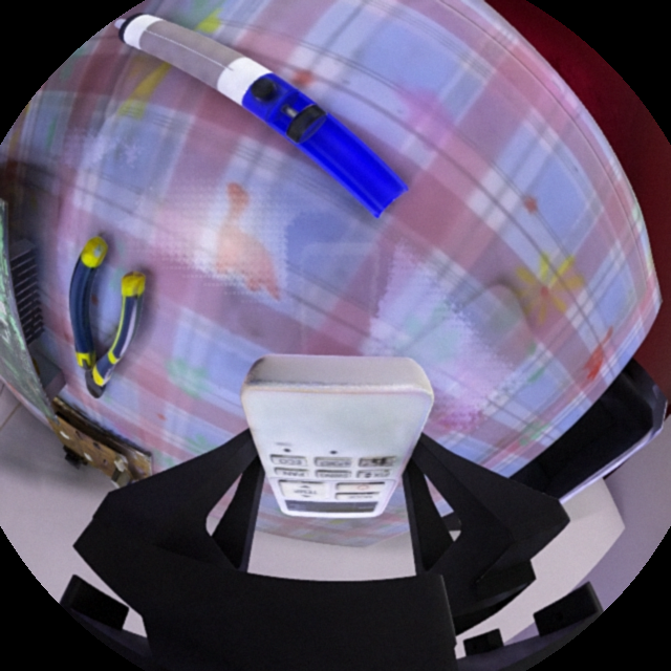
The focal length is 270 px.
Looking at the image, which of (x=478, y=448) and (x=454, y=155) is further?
(x=478, y=448)

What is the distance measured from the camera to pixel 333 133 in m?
0.09

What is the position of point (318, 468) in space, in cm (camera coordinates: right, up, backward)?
(-0.7, -5.2, -9.5)

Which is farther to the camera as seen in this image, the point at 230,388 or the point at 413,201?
the point at 230,388

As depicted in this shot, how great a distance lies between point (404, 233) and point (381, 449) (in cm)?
9.5

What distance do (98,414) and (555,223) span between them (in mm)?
440

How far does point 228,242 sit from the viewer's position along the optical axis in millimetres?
121

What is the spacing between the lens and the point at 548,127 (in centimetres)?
7.5

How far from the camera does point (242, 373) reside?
168 millimetres

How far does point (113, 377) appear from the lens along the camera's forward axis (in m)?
0.17

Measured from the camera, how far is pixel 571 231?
0.10 metres

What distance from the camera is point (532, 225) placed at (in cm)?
10.8

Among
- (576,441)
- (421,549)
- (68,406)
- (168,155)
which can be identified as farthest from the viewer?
(576,441)

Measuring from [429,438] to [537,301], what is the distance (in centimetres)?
12.0

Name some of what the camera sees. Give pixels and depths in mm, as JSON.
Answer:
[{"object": "white remote control", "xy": [329, 413], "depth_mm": 76}, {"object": "brown circuit board", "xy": [72, 444], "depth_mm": 226}]

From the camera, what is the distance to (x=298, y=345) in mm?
155

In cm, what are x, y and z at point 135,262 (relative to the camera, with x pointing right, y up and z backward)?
(-12.0, 4.4, -12.4)

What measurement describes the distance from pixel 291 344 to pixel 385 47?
0.544ft
